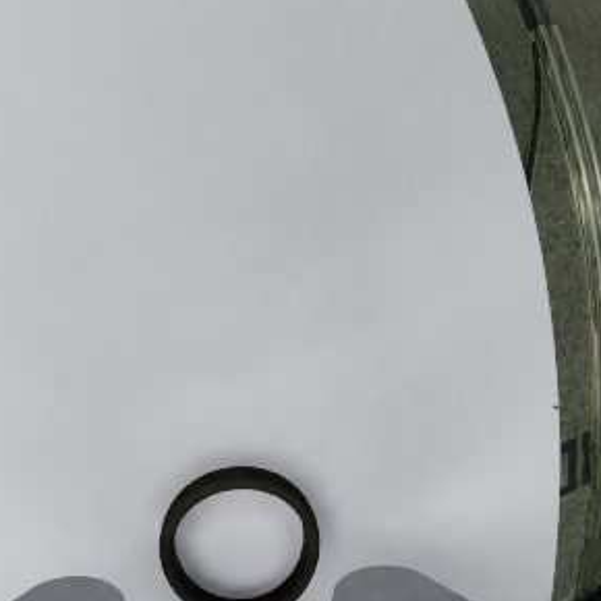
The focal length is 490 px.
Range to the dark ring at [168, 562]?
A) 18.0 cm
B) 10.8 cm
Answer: B)
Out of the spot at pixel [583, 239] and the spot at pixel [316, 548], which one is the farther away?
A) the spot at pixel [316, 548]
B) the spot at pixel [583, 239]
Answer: B)
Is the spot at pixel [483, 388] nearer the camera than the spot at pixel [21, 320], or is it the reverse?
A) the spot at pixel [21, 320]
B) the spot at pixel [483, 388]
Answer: A)
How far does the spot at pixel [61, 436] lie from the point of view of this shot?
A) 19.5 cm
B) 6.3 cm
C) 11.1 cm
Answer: C)
